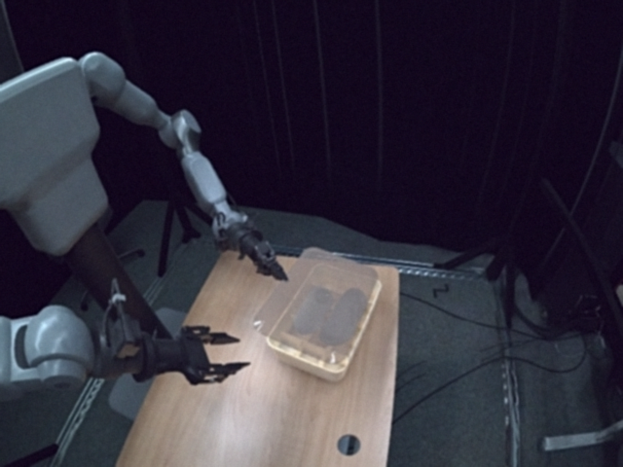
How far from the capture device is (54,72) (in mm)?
373

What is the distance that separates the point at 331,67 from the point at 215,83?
2.671 feet

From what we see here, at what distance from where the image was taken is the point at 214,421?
22.56 inches

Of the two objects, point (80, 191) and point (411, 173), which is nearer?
point (80, 191)

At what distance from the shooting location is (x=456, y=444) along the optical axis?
0.942 metres

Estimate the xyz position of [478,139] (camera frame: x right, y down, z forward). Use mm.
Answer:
(869, -489, 1349)

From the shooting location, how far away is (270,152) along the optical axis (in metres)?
1.983

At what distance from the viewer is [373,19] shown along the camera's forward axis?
1.188m

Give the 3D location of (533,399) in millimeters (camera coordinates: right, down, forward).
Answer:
(1058, 790, 1001)

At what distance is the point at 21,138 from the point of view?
1.114 feet

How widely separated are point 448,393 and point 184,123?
58.42 inches

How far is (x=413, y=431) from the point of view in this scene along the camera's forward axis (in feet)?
3.357

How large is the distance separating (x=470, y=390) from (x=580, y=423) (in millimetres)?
673

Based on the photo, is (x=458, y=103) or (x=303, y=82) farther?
(x=303, y=82)

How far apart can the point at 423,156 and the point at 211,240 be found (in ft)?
4.744

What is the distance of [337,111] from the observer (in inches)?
62.23

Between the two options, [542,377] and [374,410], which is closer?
[374,410]

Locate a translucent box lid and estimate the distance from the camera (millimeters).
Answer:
(301, 312), 604 millimeters
